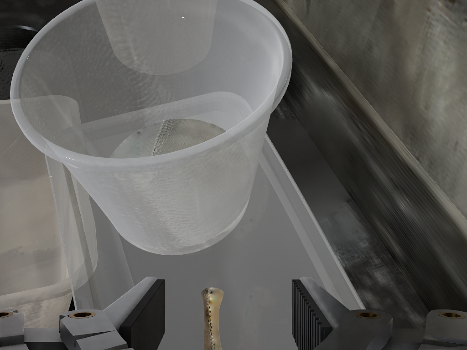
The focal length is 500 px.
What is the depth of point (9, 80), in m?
0.41
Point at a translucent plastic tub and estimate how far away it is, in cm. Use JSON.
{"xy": [197, 127], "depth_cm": 28.1}
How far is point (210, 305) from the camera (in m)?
0.22
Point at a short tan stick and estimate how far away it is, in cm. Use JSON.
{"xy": [210, 340], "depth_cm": 21.2}
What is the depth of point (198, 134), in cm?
27.8
